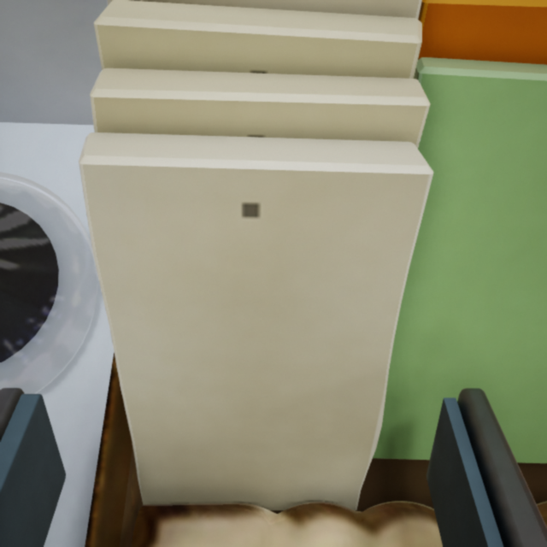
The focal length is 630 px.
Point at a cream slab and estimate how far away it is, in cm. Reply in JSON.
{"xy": [310, 262], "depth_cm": 9.9}
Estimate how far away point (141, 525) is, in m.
0.13
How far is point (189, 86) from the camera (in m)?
0.09
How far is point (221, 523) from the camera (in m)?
0.13
